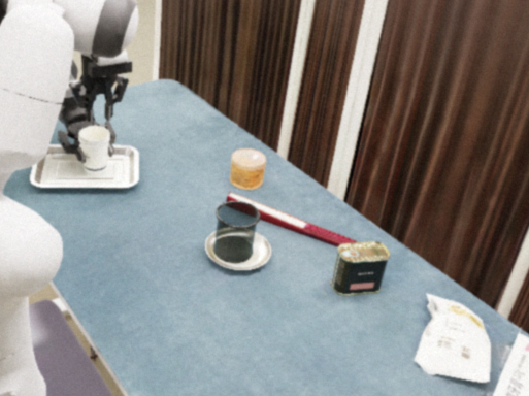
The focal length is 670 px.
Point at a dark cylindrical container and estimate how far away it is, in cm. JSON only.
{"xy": [234, 242], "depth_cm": 136.4}
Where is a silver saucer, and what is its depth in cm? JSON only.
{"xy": [259, 255], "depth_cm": 141.9}
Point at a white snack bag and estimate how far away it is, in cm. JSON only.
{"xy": [457, 327], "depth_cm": 121.9}
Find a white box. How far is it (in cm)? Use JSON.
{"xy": [519, 388], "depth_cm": 110.5}
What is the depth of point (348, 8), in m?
1.741
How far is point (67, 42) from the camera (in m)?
0.842
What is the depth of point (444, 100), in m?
1.649
